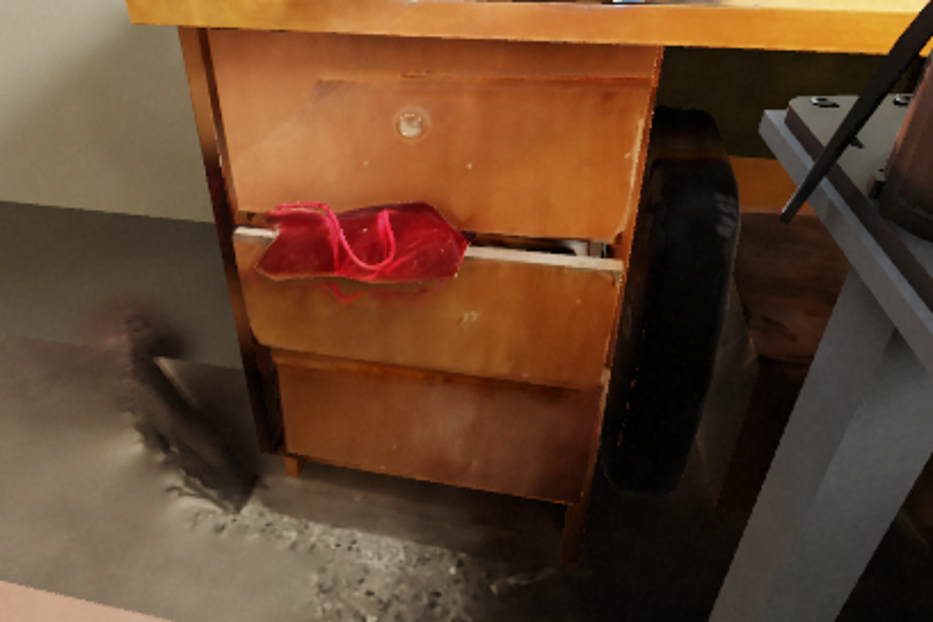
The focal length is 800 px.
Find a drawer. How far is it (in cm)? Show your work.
Position in the image: (552, 293)
Edges: (238, 267), (612, 319)
Size in the image = √((612 - 238)² + (319 - 267)²) = 378 px
Real size ≈ 36.1 cm
Distance = focal length · real size / size in the image = 800 · 36.1 / 378 = 76.4 cm
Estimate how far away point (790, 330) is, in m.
0.93
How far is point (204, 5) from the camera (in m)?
0.62
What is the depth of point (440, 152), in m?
0.70
